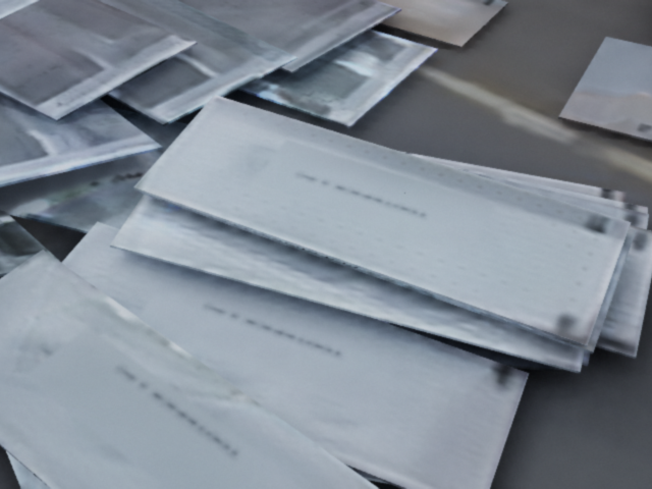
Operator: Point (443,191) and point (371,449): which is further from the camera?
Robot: point (443,191)
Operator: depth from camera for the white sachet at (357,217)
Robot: 19.0 cm
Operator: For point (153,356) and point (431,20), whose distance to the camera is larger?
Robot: point (431,20)
